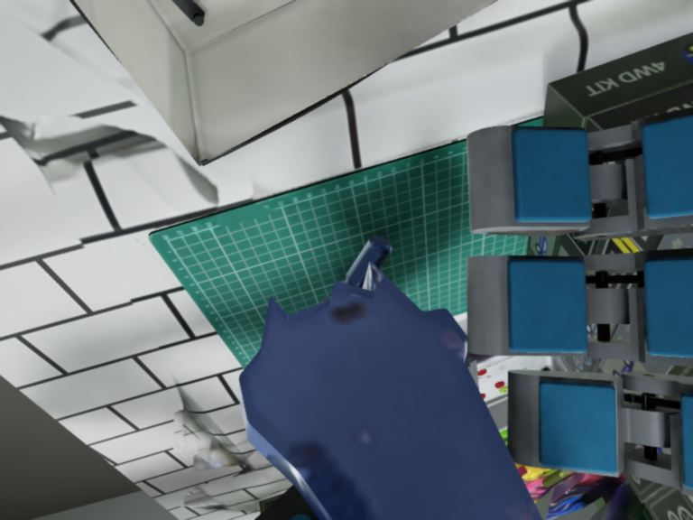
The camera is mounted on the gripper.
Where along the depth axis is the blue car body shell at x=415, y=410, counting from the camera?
I'd estimate 144 millimetres.
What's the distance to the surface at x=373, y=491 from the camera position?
About 126 millimetres from the camera.
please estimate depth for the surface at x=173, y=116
Estimated at 248 millimetres.
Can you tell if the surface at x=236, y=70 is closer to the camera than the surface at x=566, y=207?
no
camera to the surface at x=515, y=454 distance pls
Somewhere near 133 millimetres.
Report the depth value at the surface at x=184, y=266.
Around 346 millimetres.
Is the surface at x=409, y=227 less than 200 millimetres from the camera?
no
